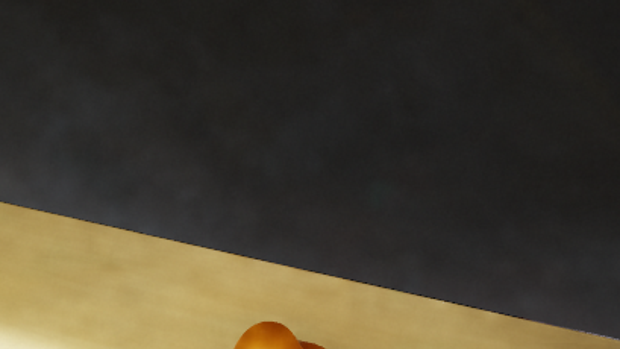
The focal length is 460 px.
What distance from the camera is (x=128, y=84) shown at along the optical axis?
115 mm

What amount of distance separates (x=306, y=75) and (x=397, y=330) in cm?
9.7

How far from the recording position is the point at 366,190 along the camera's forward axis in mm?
126

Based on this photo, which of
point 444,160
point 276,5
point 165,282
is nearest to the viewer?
point 276,5

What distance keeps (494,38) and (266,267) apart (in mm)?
114

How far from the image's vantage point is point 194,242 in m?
0.174

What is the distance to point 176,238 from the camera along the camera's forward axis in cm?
17.6

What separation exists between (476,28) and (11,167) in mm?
162

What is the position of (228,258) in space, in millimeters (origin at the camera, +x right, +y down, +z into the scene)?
(-32, 32, 172)

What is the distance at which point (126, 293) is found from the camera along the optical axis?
0.162m

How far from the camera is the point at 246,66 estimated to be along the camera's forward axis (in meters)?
0.102

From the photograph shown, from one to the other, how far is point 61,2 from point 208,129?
44mm

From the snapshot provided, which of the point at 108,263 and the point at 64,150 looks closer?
the point at 64,150

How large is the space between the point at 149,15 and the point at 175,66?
0.042ft

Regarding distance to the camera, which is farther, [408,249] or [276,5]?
[408,249]

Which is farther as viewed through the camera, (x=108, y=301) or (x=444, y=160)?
(x=108, y=301)

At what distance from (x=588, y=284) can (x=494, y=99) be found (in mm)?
75

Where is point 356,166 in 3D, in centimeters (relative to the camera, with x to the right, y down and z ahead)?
(1.2, -0.2, 11.9)

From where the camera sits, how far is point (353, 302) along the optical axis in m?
0.161

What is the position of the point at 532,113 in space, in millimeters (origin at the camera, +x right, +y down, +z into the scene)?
(44, -12, 95)

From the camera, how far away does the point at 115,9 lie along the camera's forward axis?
9.8 cm

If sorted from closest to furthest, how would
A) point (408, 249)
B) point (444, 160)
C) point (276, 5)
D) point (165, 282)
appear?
point (276, 5) → point (444, 160) → point (408, 249) → point (165, 282)

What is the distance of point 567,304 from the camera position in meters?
0.146
